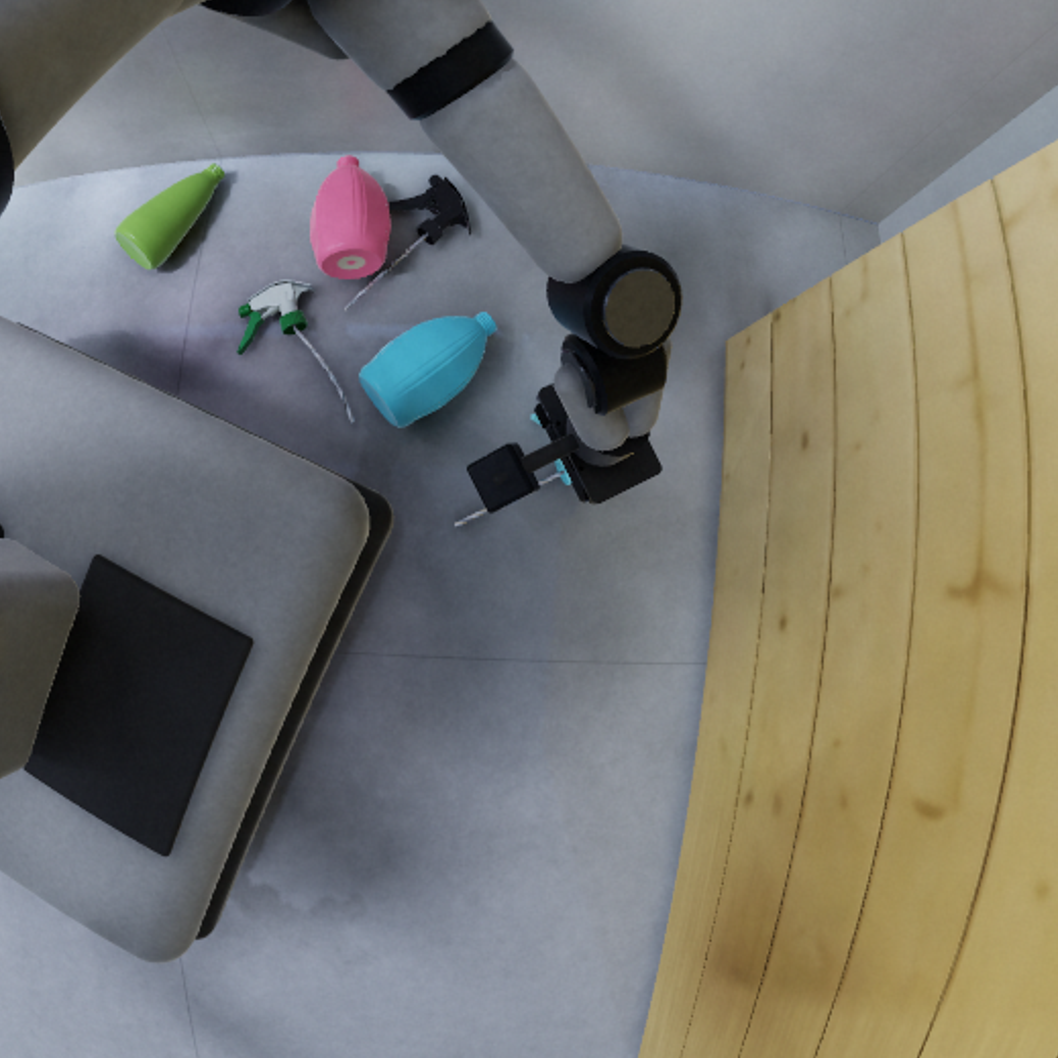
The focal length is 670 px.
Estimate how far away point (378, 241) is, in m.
0.619
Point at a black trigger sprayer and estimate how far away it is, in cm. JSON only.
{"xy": [445, 204], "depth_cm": 67.2}
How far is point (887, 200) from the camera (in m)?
0.681
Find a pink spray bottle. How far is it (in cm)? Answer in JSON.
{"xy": [341, 210], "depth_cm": 59.9}
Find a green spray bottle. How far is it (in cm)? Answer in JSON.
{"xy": [170, 213], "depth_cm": 61.0}
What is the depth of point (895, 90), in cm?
47.6
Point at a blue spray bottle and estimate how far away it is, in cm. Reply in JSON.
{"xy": [394, 376], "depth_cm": 60.3}
